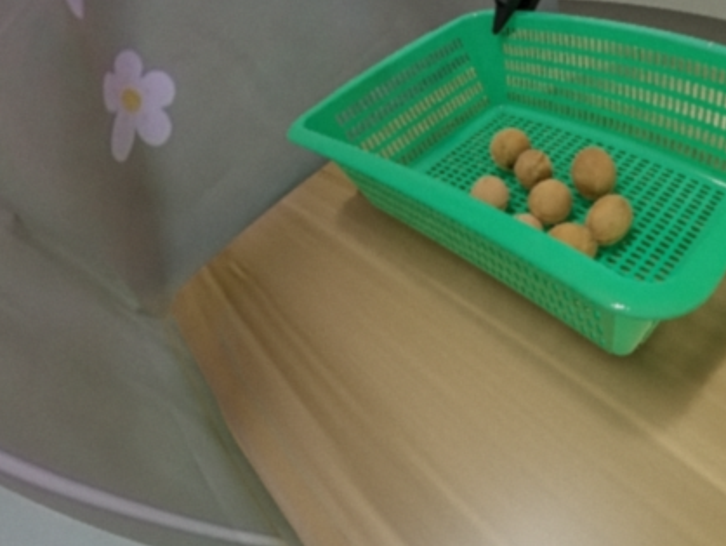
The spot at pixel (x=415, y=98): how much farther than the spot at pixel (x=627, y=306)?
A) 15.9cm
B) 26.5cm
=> B)
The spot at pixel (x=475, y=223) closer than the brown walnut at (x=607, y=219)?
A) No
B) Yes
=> B)
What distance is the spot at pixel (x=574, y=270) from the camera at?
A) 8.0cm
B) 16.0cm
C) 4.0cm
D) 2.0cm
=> B)
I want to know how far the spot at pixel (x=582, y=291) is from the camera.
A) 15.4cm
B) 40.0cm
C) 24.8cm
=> A)
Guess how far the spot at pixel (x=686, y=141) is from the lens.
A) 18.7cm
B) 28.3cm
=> B)
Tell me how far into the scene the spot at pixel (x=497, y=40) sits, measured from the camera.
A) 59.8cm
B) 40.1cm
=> B)
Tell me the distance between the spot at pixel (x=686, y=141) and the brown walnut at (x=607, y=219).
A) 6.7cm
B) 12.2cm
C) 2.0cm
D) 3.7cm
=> B)
